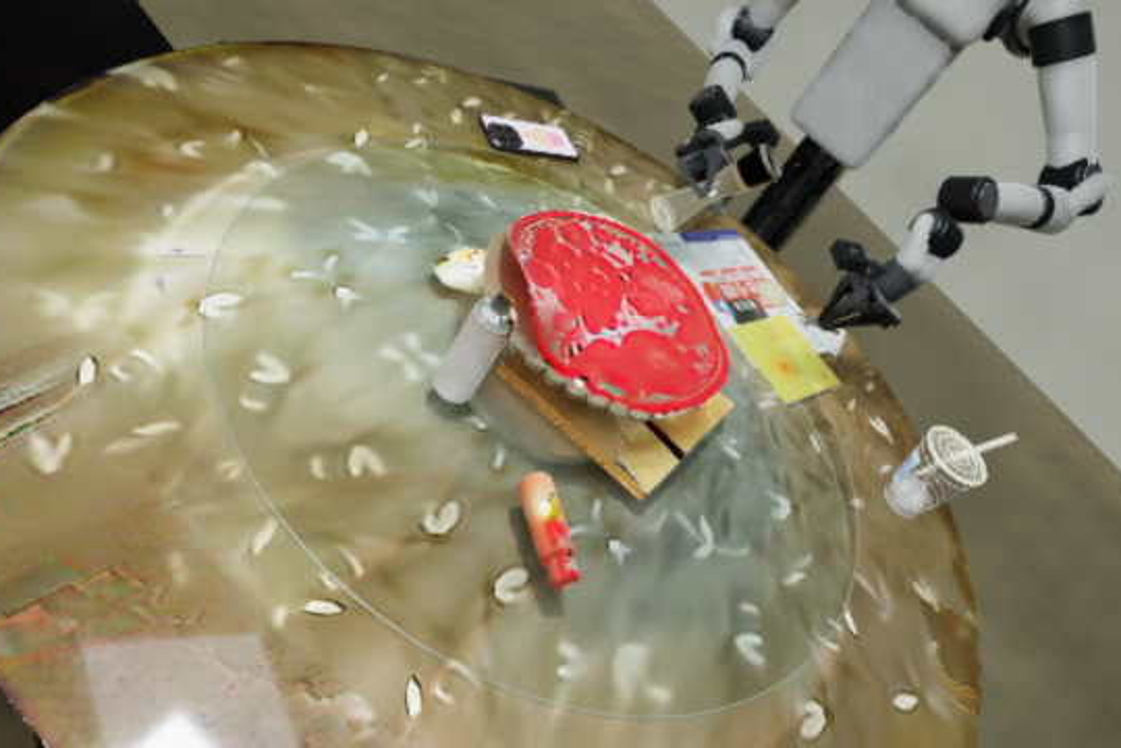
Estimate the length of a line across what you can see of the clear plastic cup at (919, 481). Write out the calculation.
True span ≈ 7.3 cm
Opposite edges: (902, 465), (942, 503)
Apparent span = √((942 − 902)² + (503 − 465)²) = 55 px
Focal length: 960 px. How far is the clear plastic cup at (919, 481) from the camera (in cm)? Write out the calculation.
Distance from the camera = focal length × true span / apparent span = 960 × 7.3 / 55 = 127.4 cm
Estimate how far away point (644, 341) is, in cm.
116.7
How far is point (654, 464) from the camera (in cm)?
114.9
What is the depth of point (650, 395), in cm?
110.1
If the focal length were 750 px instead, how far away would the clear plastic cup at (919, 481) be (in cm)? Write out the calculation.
Distance from the camera = focal length × true span / apparent span = 750 × 7.3 / 55 = 99.5 cm
